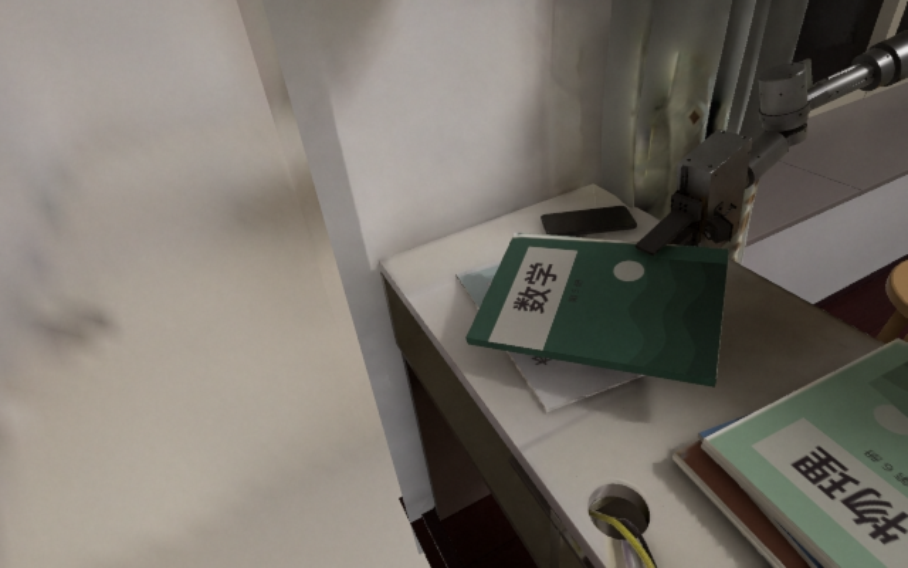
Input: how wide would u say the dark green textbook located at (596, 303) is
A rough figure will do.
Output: I'd put it at 26 cm.
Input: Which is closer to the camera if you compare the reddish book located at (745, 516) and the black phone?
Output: The reddish book is closer.
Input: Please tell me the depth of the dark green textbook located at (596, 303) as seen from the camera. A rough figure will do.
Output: Roughly 60 cm from the viewpoint.
